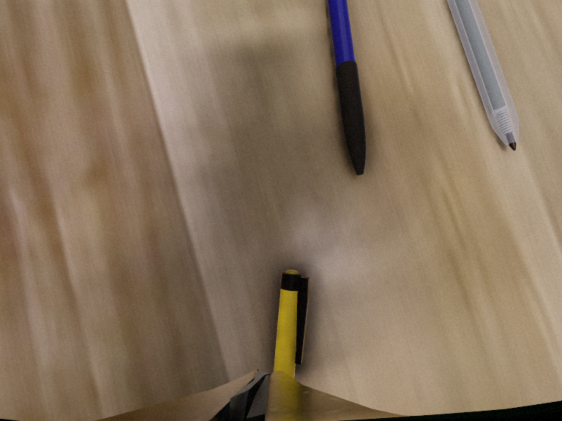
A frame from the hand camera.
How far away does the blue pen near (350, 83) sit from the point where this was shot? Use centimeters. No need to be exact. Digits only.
12

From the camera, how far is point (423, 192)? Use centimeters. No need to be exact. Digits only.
13

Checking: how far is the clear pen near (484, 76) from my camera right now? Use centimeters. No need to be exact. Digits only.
12

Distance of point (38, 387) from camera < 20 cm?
yes

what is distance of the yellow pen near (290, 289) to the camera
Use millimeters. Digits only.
110

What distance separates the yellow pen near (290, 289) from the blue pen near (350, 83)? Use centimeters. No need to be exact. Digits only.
10

